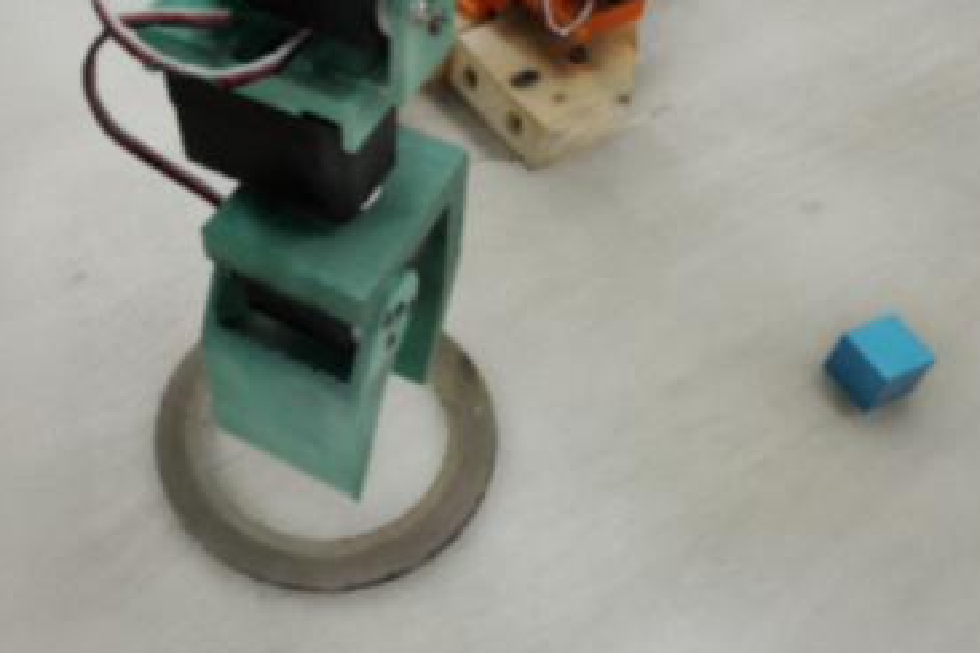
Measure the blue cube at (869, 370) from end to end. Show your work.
Physical size: about 2.7 cm
Endpoints: (846, 394), (910, 330)
Size in the image = sqrt((910 - 846)^2 + (394 - 330)^2) = 91 px
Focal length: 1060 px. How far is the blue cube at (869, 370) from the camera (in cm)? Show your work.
Depth = focal length * physical size / size in the image = 1060 * 2.7 / 91 = 31.5 cm
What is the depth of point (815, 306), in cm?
35.4
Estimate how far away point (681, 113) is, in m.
0.414
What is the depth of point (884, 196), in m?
0.384
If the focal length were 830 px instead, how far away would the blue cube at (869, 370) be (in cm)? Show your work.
Depth = focal length * physical size / size in the image = 830 * 2.7 / 91 = 24.6 cm
